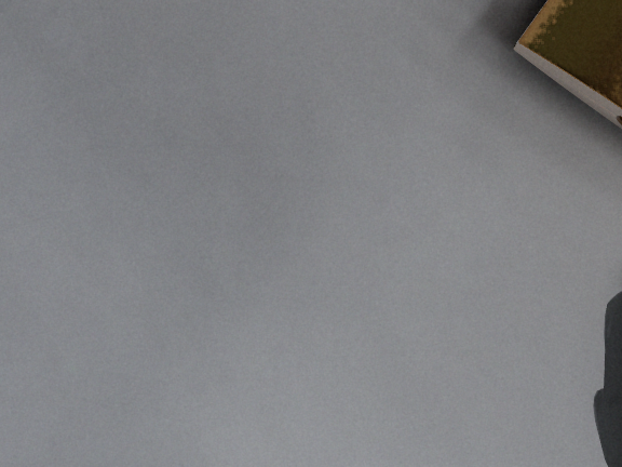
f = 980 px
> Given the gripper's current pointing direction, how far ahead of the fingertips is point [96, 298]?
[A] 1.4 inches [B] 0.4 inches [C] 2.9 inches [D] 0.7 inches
C
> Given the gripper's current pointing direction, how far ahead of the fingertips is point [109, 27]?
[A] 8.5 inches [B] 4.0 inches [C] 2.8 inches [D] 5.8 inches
B
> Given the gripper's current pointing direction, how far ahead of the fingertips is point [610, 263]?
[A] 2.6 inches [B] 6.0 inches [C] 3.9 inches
A
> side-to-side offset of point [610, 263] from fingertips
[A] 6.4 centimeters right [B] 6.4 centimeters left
A
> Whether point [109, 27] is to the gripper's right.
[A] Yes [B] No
B
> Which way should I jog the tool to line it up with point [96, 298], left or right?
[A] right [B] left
B
